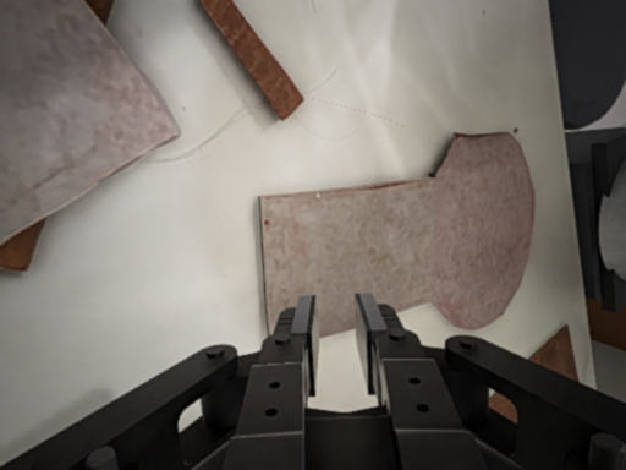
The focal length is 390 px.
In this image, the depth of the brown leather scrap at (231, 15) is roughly 18.7 cm.
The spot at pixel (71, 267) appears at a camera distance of 17.7 cm.
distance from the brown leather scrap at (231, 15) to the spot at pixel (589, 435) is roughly 20.5 cm
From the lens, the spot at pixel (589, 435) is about 7.4 cm away.
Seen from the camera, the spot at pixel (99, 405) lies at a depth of 19.1 cm.
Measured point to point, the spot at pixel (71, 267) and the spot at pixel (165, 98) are 8.9 cm apart.
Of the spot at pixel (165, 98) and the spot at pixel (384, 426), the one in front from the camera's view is the spot at pixel (384, 426).
